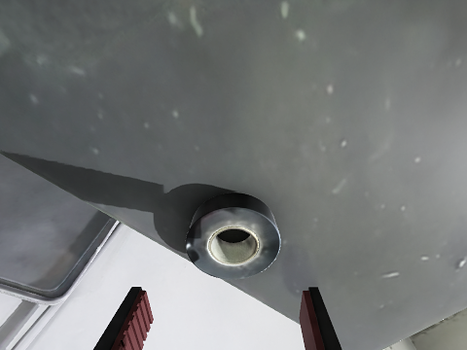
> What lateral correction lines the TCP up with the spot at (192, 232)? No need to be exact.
Left: 1 inch
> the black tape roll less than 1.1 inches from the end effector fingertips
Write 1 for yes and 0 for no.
0
